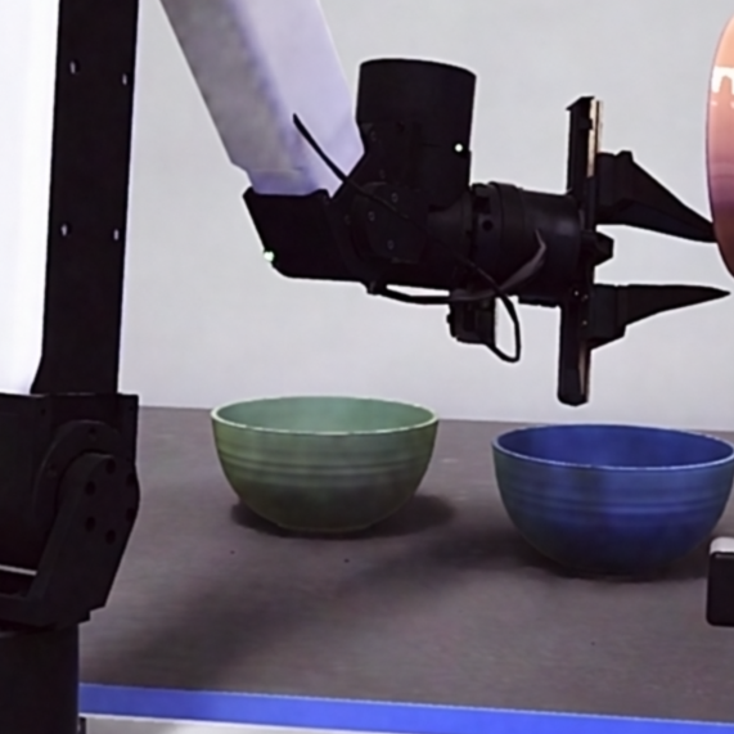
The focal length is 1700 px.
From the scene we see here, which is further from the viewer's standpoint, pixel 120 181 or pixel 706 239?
pixel 706 239

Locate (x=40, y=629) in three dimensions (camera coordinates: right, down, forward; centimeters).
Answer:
(-12.1, 9.8, 63.7)

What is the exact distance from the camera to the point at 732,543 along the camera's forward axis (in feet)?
1.833

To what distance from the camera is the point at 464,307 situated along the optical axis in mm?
962

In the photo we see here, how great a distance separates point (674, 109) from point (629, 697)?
2.621 ft

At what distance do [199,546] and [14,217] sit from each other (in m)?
0.444

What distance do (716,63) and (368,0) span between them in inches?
26.02

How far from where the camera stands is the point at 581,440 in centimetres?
108.0

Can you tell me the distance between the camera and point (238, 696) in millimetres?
775

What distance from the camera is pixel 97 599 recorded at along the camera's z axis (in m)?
0.648

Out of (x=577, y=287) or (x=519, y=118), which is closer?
(x=577, y=287)

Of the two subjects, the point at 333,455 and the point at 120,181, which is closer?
the point at 120,181

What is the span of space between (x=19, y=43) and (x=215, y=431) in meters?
0.481

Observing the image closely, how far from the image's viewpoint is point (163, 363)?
1572 millimetres

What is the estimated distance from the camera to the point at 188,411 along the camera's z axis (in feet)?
5.048

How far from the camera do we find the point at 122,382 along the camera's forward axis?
1581 mm

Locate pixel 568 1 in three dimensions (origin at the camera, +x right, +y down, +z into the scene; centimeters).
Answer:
(17.4, -31.5, 146.8)
